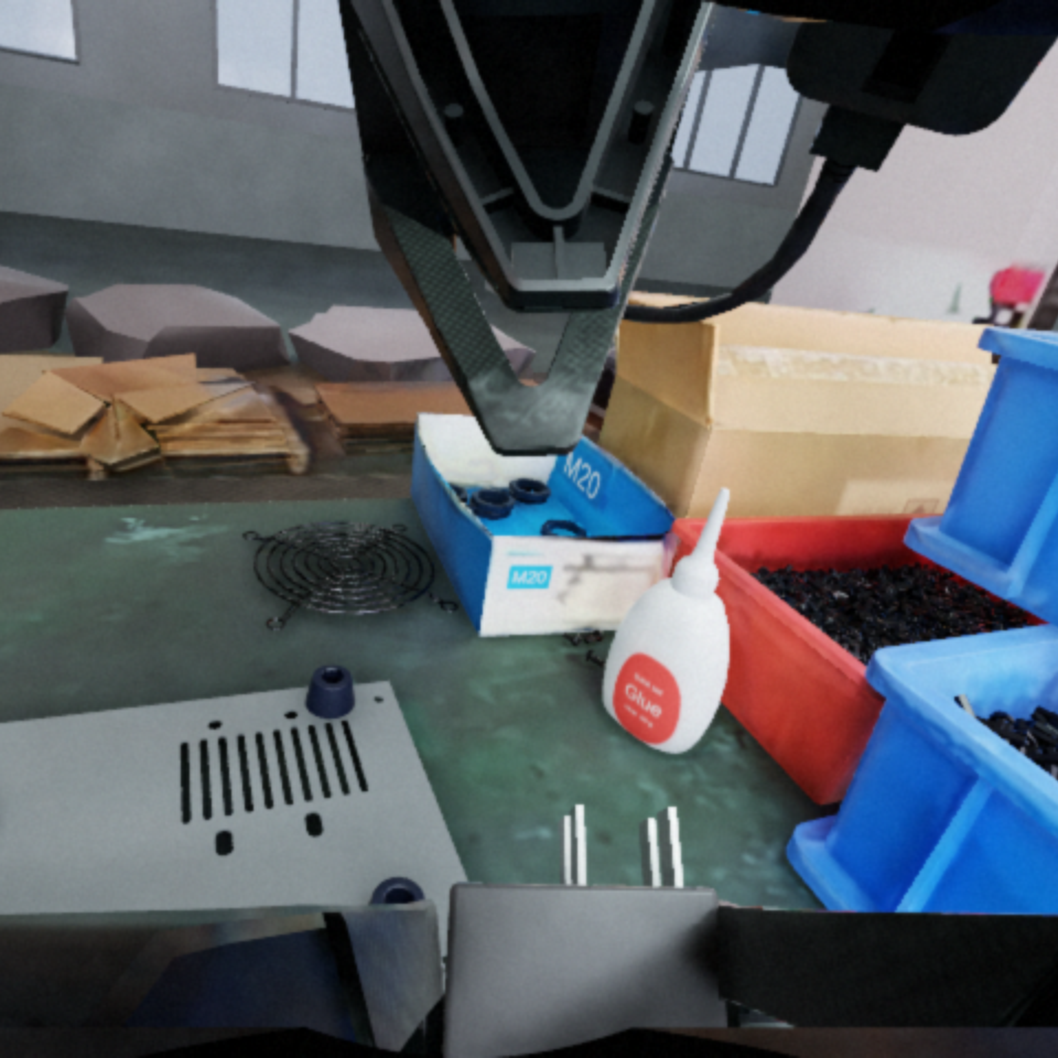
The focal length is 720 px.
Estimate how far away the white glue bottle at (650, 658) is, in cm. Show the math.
Actual size: about 4.5 cm
Edge pixels: (610, 645), (724, 684)
Size in pixels = sqrt((724 - 610)^2 + (684 - 645)^2) = 120 px
Depth = focal length * actual size / size in pixels = 720 * 4.5 / 120 = 27.0 cm
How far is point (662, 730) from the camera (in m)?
0.275
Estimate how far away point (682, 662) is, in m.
0.262
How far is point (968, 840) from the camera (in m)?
0.189
